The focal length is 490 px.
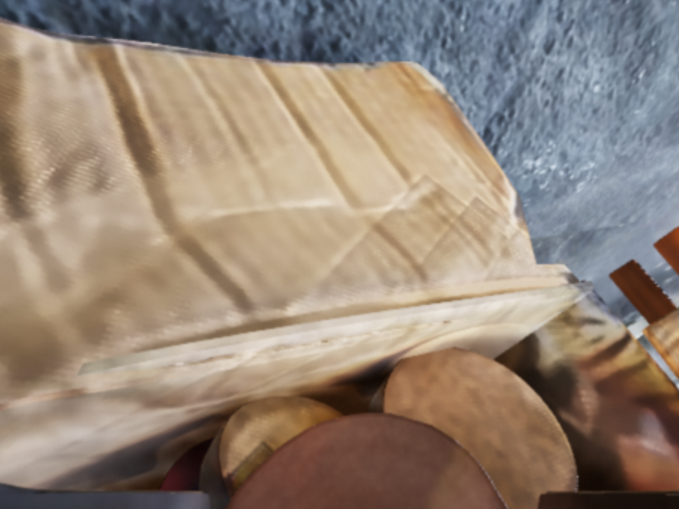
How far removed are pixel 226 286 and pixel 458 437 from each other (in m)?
0.095

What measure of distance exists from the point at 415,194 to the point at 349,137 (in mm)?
39

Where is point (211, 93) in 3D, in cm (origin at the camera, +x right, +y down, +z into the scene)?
(-5.2, -6.5, 20.1)

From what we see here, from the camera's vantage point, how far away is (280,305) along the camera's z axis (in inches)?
5.50

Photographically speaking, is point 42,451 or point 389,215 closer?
point 42,451

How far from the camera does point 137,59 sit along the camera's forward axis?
19.6cm

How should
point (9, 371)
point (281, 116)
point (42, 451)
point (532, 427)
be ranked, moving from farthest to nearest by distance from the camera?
point (281, 116)
point (532, 427)
point (42, 451)
point (9, 371)

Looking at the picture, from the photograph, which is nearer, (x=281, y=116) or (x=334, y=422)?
(x=334, y=422)

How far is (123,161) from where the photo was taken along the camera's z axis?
0.149 m

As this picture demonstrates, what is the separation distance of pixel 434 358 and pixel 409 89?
5.74 inches

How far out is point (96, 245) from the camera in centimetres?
12.4

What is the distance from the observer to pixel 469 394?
181 millimetres

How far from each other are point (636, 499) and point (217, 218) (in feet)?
0.406

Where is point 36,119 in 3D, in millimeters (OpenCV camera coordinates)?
(-86, -39, 143)

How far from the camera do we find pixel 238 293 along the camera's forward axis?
0.445 ft

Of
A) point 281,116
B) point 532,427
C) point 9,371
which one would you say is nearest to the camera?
point 9,371

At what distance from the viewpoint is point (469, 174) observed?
23.0cm

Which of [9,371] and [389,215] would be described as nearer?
[9,371]

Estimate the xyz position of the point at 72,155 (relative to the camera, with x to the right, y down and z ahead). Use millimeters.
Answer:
(-75, -28, 140)

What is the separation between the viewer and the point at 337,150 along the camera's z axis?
8.07 inches

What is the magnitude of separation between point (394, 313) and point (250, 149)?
0.085 m

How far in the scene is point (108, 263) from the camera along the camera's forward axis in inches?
4.82

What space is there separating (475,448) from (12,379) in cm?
13.5
